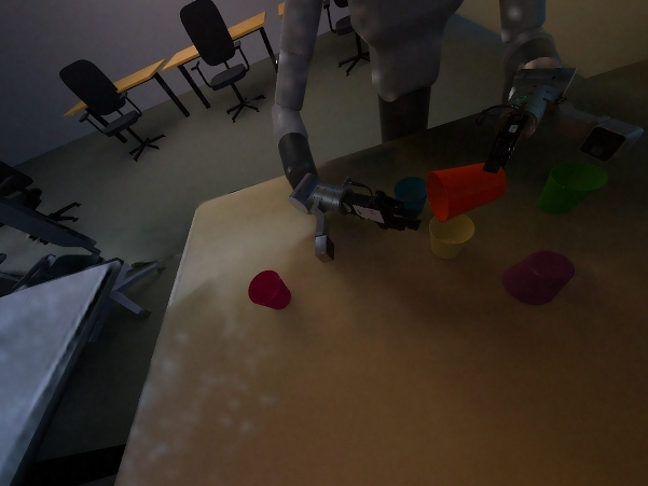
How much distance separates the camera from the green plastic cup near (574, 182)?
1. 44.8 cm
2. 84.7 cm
1

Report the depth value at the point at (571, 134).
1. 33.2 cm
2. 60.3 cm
1

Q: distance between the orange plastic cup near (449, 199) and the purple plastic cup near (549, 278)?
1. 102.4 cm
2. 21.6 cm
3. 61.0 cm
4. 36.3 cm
2

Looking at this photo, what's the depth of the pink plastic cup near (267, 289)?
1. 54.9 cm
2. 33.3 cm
1

